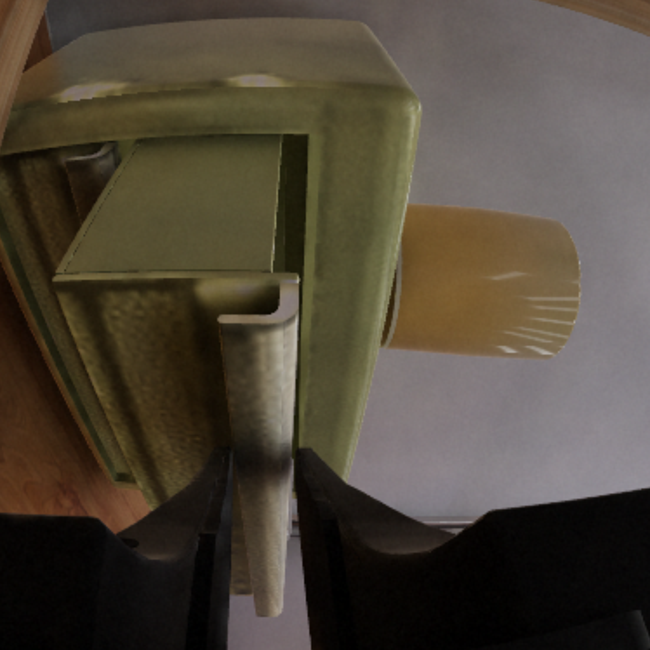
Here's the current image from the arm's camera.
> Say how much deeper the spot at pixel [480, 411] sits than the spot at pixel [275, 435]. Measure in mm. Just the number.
419
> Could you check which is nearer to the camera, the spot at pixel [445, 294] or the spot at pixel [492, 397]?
spot at pixel [445, 294]
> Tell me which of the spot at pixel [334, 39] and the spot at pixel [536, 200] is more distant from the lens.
spot at pixel [536, 200]
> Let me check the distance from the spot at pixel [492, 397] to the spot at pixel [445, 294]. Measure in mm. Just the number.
344
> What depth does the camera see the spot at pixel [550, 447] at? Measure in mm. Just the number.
591
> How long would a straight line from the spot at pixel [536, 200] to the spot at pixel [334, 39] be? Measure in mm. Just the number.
229
